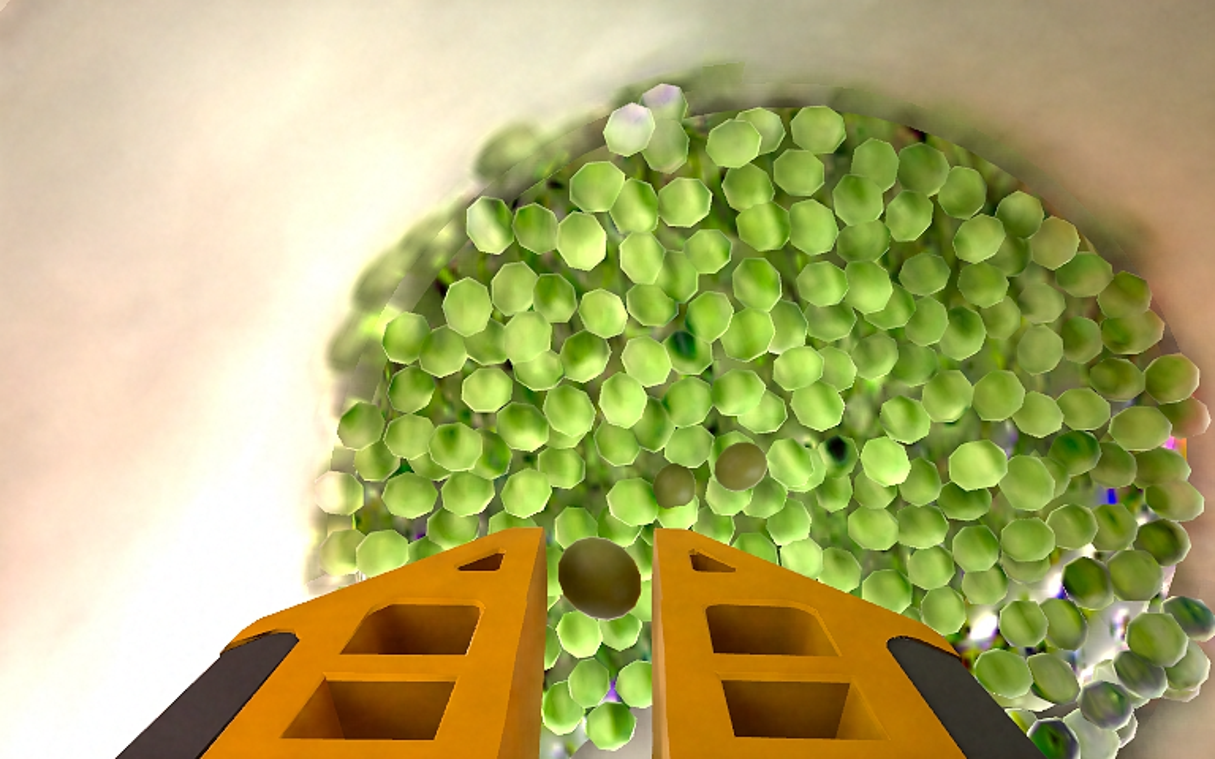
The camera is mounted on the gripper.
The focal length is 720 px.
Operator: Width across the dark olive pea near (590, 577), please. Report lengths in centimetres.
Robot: 1.0 cm
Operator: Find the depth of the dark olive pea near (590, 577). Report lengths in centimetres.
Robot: 8.9 cm
